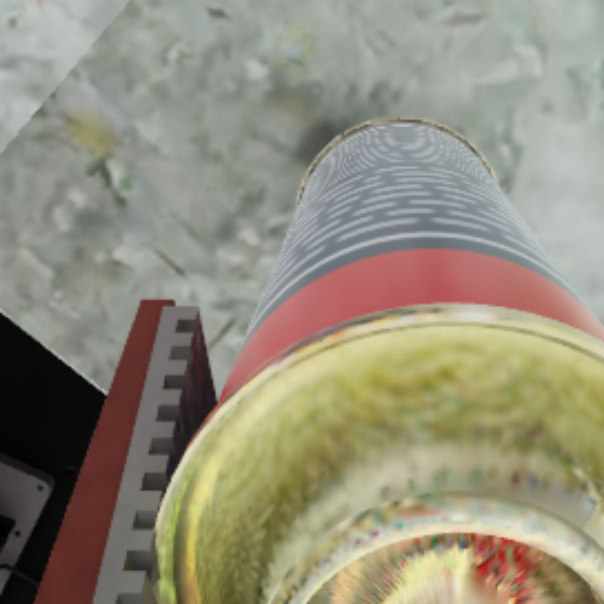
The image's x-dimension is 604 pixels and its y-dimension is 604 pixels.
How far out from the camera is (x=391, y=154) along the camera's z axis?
6.64 inches

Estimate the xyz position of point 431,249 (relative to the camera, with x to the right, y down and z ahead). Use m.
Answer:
(0.015, -0.006, 0.098)

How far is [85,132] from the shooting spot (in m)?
0.254

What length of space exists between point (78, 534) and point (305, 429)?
23 millimetres

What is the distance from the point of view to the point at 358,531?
6.7 centimetres

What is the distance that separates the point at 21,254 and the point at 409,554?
218 millimetres

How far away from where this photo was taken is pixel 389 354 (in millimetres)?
76

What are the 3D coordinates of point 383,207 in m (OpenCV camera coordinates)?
(0.012, -0.014, 0.123)

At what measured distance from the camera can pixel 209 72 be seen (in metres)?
0.247

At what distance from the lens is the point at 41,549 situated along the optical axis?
3.141 feet

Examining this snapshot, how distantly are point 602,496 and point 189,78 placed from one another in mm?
202

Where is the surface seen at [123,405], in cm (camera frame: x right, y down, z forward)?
(-1.8, 1.1, 9.1)

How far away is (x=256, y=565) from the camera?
0.247ft

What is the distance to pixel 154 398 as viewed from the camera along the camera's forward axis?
0.299 feet

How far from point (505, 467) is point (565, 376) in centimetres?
1.1

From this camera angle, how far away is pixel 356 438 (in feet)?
0.239

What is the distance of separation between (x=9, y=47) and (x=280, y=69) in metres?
0.076
